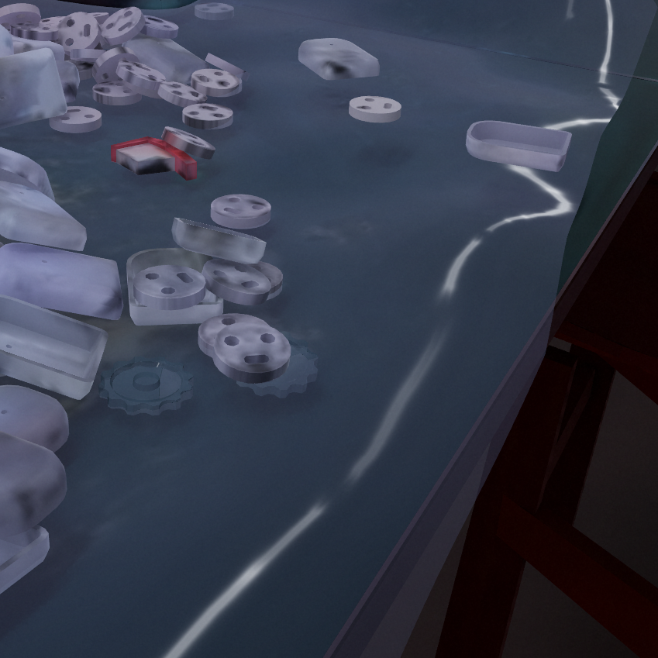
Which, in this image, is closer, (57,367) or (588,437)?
(57,367)

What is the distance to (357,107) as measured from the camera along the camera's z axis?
394 mm

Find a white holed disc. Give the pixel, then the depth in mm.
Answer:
(226,83), 432 mm

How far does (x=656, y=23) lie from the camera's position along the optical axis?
581 millimetres

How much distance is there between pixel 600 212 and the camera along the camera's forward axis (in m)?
0.374

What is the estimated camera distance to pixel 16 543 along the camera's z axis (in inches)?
8.35

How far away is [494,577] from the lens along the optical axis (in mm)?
1070

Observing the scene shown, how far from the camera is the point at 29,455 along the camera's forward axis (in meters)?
0.217

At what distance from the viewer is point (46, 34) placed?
17.21 inches

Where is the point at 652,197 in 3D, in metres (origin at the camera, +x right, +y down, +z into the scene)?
(0.329, -0.134, 1.201)

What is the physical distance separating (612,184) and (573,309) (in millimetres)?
600

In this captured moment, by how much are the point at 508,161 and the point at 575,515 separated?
3.811 ft

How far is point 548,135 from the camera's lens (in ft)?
1.235

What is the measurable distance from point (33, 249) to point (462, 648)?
917 mm

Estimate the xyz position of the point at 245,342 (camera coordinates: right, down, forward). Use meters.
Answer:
(-0.019, 0.003, 0.266)

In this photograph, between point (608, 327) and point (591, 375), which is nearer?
point (608, 327)

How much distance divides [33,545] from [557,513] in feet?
4.306

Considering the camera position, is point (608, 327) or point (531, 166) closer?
point (531, 166)
